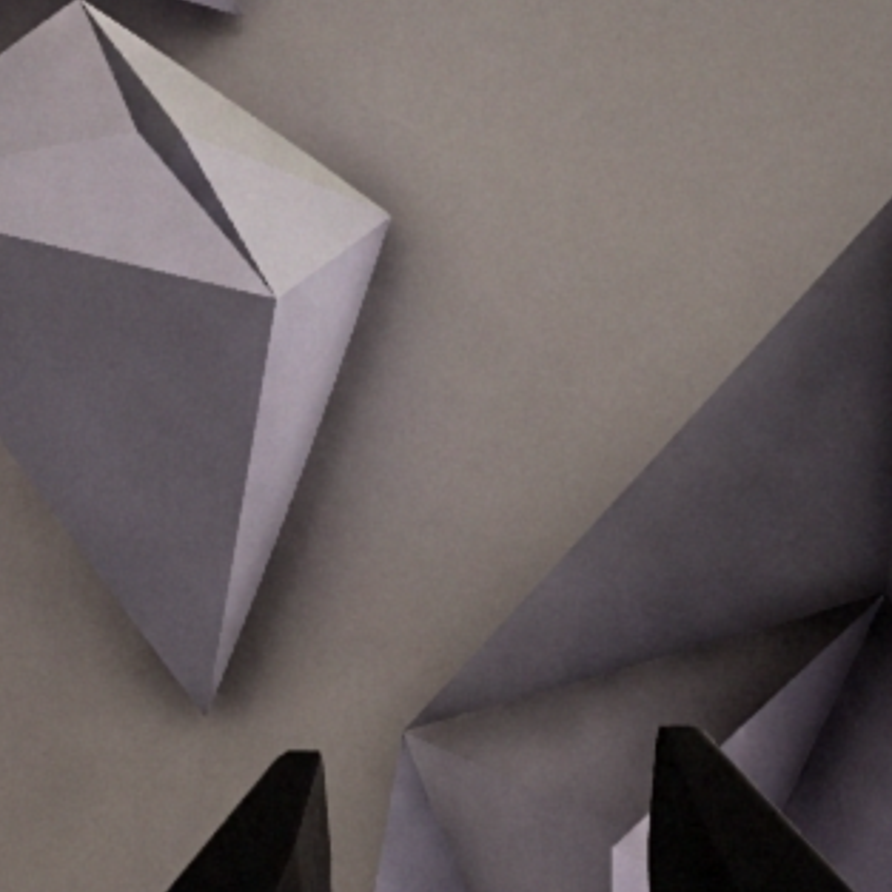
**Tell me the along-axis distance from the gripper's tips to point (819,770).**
7.6 cm

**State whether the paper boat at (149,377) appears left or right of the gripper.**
left

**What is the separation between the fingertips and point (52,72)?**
19.9 cm

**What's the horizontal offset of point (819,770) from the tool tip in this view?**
right: 5.0 cm

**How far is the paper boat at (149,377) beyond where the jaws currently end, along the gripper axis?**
12.6 cm

